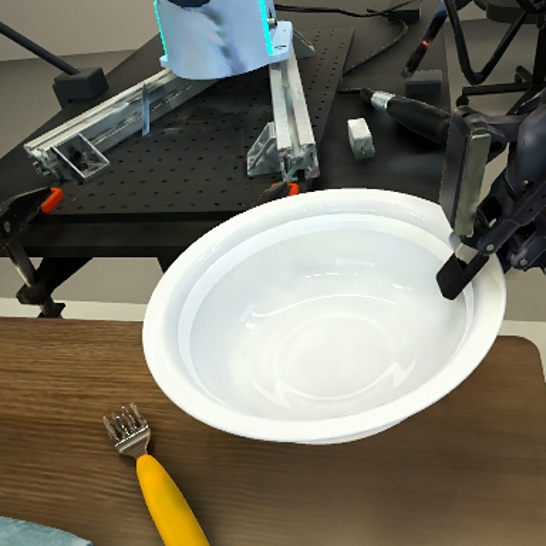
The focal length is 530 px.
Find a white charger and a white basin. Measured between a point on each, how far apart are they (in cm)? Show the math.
White charger: pixel (366, 148), depth: about 60.1 cm
White basin: pixel (295, 360), depth: about 35.8 cm
Gap in the image plane: about 21.0 cm
Depth gap = 60.1 - 35.8 = 24.3 cm
Straight-line distance = sqrt(gap in the image plane^2 + depth gap^2) = sqrt(21.0^2 + 24.3^2) = 32.1 cm
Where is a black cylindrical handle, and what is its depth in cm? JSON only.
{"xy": [431, 128], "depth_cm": 59.6}
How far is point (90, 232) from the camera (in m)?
0.549
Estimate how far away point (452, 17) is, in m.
0.231
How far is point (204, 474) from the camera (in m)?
0.358
